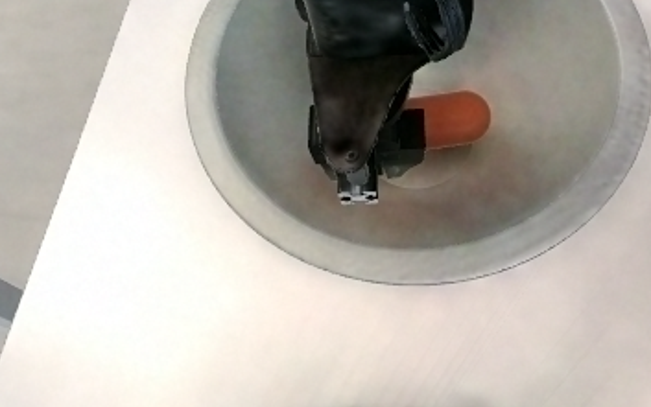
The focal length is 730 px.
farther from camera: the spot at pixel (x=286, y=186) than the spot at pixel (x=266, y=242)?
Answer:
yes
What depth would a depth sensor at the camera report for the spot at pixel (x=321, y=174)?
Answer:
0.293 meters
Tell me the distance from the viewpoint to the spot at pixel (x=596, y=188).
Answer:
0.222 meters
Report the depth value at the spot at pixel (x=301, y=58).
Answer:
0.302 meters
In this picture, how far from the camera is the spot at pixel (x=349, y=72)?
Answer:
0.211 meters
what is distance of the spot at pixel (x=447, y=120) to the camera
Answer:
0.278 meters
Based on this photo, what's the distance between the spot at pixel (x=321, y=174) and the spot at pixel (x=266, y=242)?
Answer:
0.067 meters
